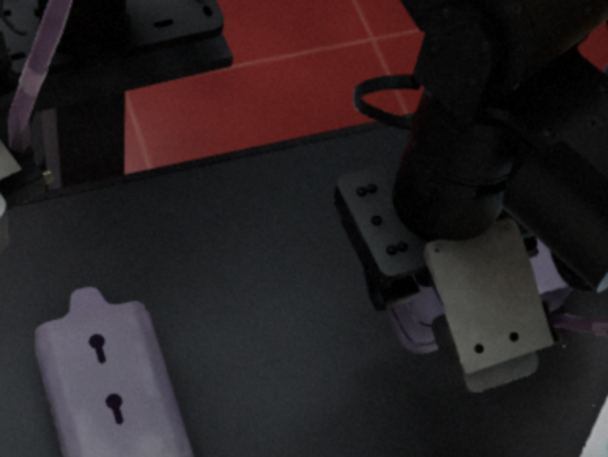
how far away is the purple housing seen at (136, 413) from the camera in this shot
Answer:
around 72.4 cm
What's the 3D distance the surface at (350, 112) to the purple housing seen at (136, 413)?
Answer:
around 115.4 cm
Distance of the surface at (559, 367) relative to the surface at (100, 3)?
Answer:
around 39.6 cm
For this image, determine the depth of the surface at (100, 3).
Answer:
around 82.3 cm
How big is the depth gap between the surface at (300, 63) and the surface at (489, 216)?
Answer:
around 124.5 cm
Say how far the surface at (300, 63) is from the surface at (489, 216).
Answer:
around 127.3 cm
